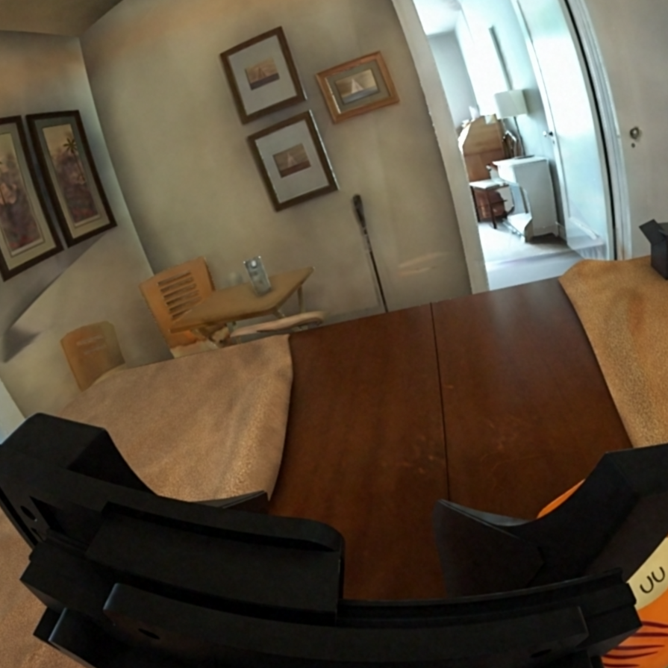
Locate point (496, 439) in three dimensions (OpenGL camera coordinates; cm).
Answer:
(13.8, -9.1, -29.0)

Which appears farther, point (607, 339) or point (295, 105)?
point (295, 105)

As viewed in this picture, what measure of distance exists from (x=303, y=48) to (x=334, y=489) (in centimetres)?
188.1

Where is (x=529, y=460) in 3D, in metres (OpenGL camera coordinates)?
(0.153, -0.101, -0.256)

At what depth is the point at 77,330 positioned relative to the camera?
4.877ft

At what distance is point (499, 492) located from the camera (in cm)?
24.2

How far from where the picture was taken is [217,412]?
467 mm

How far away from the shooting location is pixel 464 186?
5.201 feet

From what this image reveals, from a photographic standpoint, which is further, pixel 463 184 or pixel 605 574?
pixel 463 184

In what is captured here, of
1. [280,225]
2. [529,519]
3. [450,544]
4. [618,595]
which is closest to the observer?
[618,595]

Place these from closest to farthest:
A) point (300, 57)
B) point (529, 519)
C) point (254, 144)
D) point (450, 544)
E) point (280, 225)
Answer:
point (450, 544), point (529, 519), point (300, 57), point (254, 144), point (280, 225)

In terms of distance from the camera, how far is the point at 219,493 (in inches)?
11.46

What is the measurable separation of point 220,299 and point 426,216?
107.3 cm

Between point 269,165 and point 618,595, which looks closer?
point 618,595

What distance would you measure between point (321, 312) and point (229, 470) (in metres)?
0.369

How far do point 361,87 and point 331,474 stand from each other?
1.716m

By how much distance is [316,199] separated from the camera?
179.6cm

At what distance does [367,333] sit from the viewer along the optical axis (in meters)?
0.553

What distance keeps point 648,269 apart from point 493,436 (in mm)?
392

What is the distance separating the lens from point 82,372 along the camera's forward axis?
4.815 feet

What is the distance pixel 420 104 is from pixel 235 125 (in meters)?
0.935

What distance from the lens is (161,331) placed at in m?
1.849

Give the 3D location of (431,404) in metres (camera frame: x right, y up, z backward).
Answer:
(0.098, -0.071, -0.363)
